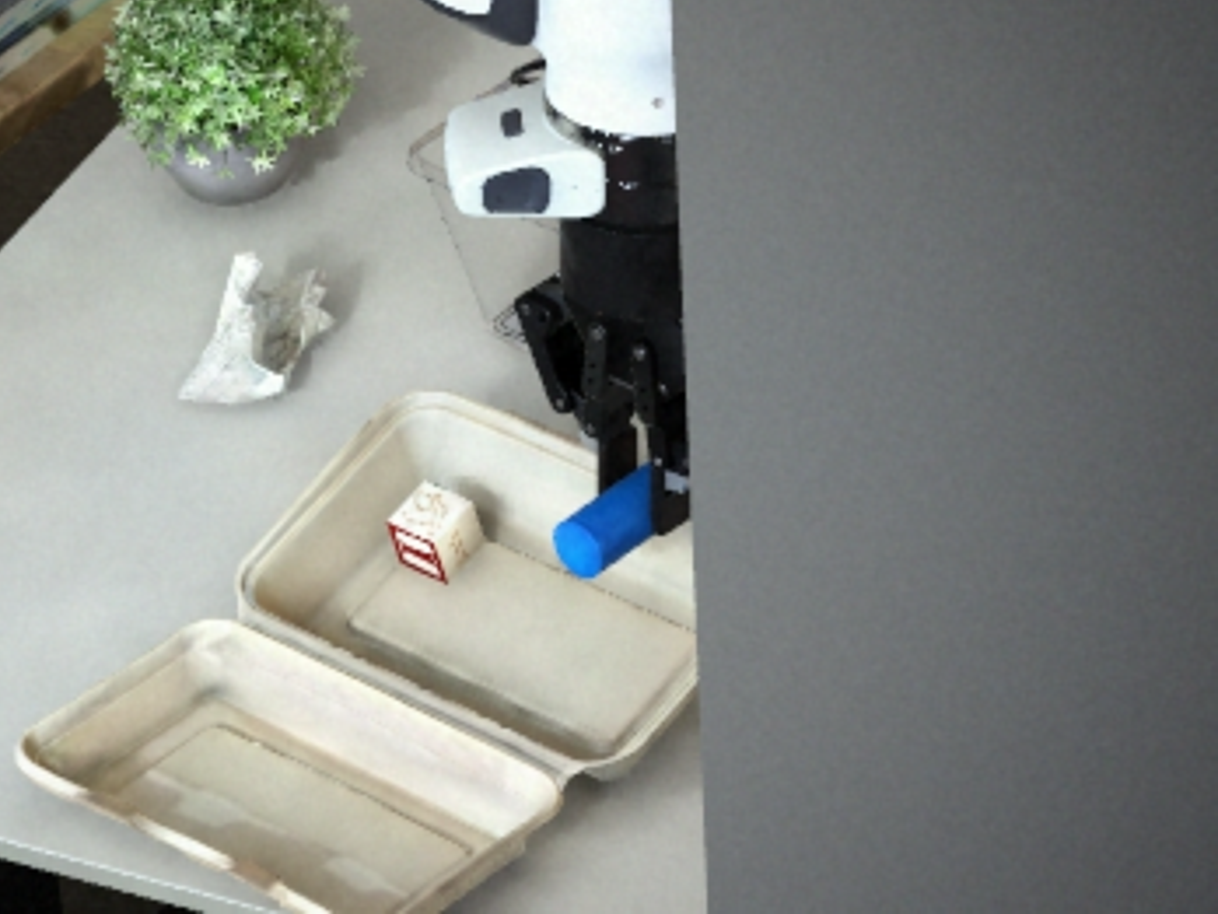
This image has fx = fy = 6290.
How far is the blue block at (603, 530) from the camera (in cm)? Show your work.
True size ≈ 4.9 cm
Edges: (562, 560), (650, 498)
Apparent size = √((650 - 562)² + (560 - 498)²) = 108 px
Distance = focal length · true size / apparent size = 6290 · 4.9 / 108 = 285.4 cm
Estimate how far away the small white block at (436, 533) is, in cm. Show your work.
True size ≈ 4.1 cm
Edges: (403, 504), (468, 560)
Apparent size = √((468 - 403)² + (560 - 504)²) = 86 px
Distance = focal length · true size / apparent size = 6290 · 4.1 / 86 = 299.9 cm
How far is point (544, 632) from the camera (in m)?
2.934
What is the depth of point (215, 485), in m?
3.082
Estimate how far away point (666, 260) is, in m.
2.775
